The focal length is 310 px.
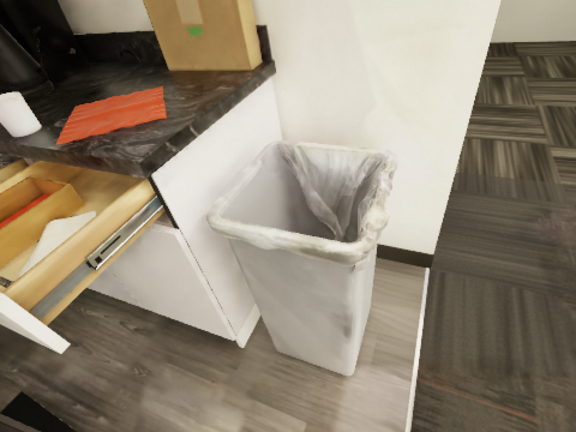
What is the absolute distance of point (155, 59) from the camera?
1.18 metres

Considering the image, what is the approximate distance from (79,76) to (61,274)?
931 millimetres

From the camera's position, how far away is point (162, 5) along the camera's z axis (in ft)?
3.02

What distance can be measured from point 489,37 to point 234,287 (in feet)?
3.33

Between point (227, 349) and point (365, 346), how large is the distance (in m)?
0.53

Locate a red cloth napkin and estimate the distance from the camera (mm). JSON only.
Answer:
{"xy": [81, 129], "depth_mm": 761}

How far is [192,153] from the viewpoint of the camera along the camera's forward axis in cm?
76.0

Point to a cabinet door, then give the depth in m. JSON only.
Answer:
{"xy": [151, 258], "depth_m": 0.908}

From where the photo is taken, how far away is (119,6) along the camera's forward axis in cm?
110.6

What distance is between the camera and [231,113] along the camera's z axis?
871 millimetres

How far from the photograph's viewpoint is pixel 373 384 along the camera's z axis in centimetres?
102.6

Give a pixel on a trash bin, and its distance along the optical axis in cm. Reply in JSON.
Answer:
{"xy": [335, 196], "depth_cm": 89.0}

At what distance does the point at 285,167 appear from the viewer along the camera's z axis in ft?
3.14

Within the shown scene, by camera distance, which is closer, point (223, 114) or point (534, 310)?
point (223, 114)

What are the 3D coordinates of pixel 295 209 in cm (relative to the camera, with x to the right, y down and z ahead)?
(3.0, -2.3, 105.9)

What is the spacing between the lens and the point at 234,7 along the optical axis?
84.4cm

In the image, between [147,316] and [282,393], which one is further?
[147,316]

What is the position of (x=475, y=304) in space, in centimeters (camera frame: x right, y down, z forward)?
(74.5, 34.9, 117.7)

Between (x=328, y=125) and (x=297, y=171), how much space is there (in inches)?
10.59

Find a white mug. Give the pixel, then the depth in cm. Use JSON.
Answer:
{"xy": [13, 111], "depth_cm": 74.2}

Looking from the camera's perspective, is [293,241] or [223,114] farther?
[223,114]
